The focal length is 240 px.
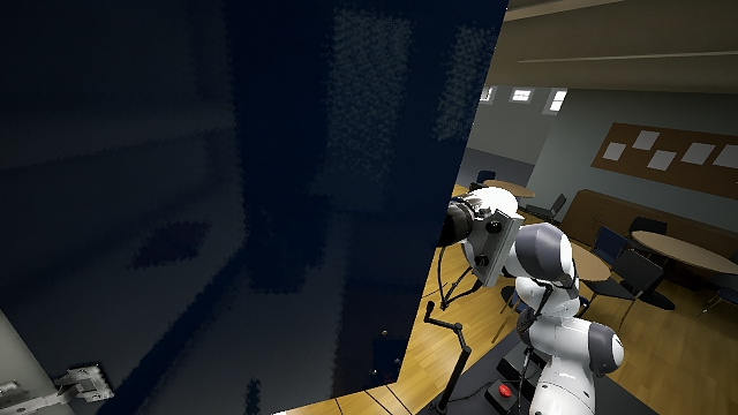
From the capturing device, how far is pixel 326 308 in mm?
315

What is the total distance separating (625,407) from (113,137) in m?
1.631

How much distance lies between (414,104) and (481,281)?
1.060 feet

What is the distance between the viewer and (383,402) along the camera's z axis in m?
1.663

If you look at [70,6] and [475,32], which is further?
[475,32]

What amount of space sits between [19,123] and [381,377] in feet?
1.711

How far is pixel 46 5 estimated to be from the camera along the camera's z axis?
141 millimetres

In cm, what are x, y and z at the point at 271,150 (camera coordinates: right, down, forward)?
(-8.7, -5.1, 21.1)

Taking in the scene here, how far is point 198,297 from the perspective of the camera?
0.833ft

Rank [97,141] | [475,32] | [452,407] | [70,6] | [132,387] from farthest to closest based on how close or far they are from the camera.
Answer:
[452,407]
[132,387]
[475,32]
[97,141]
[70,6]

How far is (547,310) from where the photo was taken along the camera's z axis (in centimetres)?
57.1

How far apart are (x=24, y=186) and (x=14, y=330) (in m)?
0.158

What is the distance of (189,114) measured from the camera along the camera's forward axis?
183 mm

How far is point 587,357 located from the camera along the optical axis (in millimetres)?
560

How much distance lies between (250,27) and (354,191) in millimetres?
157

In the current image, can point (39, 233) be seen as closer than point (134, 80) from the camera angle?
No

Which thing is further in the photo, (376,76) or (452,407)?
(452,407)

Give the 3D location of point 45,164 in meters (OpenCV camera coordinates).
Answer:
(-0.236, -0.031, 0.172)

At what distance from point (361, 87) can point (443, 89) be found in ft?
0.273

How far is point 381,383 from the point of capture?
43.7 centimetres

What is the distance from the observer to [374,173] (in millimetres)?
250

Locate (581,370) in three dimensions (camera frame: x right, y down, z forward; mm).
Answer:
(519, 398, 576)

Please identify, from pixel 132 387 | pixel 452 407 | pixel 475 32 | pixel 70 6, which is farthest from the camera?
pixel 452 407
